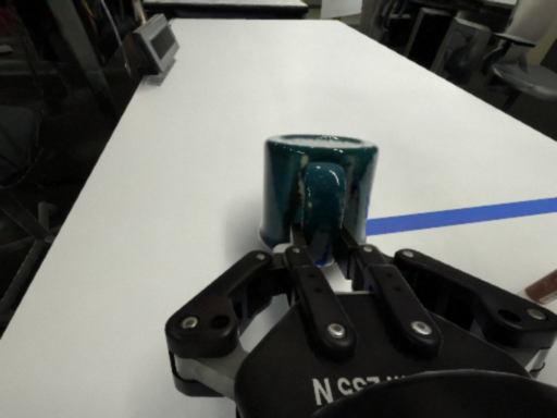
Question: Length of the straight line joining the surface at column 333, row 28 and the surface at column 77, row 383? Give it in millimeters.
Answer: Around 1304 millimeters

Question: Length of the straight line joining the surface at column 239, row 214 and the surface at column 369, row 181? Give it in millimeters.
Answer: Around 154 millimeters

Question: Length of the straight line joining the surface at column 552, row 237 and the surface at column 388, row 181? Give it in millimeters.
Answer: Around 185 millimeters

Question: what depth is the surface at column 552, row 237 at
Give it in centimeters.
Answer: Around 28 centimeters

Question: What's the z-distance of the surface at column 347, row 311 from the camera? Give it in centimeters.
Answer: Around 9 centimeters

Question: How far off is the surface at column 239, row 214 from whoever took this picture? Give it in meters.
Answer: Around 0.29 meters

